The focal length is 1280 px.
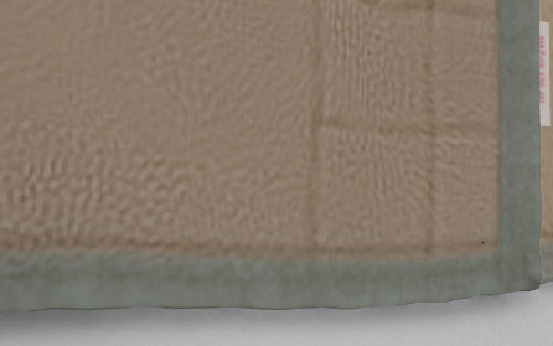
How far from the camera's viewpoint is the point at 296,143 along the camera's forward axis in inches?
11.19

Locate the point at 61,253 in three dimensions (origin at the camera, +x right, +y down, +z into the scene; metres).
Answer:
(-0.041, 0.016, 0.250)

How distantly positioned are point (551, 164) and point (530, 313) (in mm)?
40

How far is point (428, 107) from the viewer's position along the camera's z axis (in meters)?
0.31

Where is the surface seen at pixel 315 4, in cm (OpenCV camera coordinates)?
(0.9, -3.8, 28.8)

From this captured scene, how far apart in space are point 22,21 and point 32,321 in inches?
2.29

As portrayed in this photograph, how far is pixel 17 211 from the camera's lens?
244mm

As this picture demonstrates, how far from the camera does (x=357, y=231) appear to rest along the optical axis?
11.55 inches

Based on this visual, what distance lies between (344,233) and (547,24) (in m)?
0.09

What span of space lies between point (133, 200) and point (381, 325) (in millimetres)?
77

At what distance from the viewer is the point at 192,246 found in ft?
0.88

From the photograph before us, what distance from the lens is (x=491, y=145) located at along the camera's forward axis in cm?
31.9

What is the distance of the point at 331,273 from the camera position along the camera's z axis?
289 mm

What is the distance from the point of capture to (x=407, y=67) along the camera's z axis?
304mm

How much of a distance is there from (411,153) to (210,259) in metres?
0.06

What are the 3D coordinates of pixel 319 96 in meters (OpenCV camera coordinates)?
(0.010, -0.017, 0.288)

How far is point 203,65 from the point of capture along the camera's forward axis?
27.1 cm
